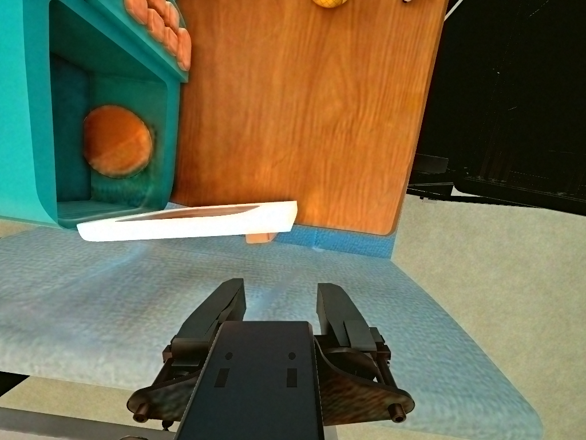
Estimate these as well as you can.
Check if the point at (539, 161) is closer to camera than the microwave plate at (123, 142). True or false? false
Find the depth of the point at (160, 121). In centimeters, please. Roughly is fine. 24 cm
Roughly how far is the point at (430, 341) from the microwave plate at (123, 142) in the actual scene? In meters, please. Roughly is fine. 0.43 m
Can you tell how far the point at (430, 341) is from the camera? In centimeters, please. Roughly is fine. 25 cm
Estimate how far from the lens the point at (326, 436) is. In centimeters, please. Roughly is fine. 66 cm
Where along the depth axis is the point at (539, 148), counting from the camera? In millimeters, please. 262 mm
